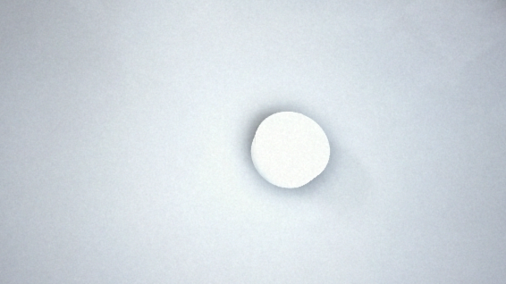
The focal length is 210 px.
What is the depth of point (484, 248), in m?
0.07
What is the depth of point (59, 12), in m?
0.12
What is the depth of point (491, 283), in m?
0.07
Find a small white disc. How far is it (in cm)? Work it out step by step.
Location: (287, 146)
Endpoints: (255, 133), (324, 167)
Apparent span = √((324 − 255)² + (167 − 133)²) = 77 px
True span ≈ 2.8 cm
Depth = focal length × true span ÷ apparent span = 210 × 2.8 ÷ 77 = 7.6 cm
